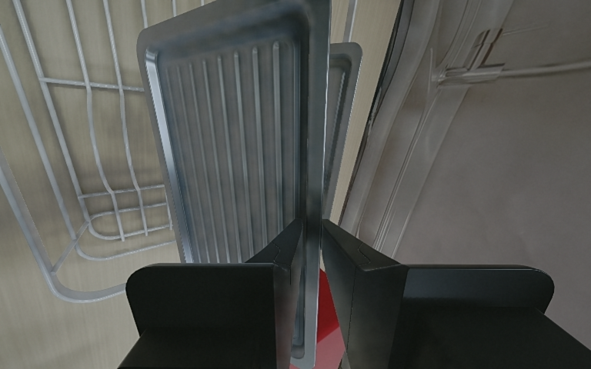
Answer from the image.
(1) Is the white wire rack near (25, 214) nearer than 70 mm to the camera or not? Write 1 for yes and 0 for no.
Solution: 0
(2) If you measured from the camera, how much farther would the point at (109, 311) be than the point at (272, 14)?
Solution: 200 mm
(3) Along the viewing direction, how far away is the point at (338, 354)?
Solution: 382 mm
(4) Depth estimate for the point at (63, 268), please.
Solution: 239 mm
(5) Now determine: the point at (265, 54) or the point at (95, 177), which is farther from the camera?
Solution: the point at (95, 177)
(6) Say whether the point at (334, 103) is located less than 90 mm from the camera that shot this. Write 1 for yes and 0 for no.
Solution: 0
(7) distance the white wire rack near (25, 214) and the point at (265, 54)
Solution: 201 mm
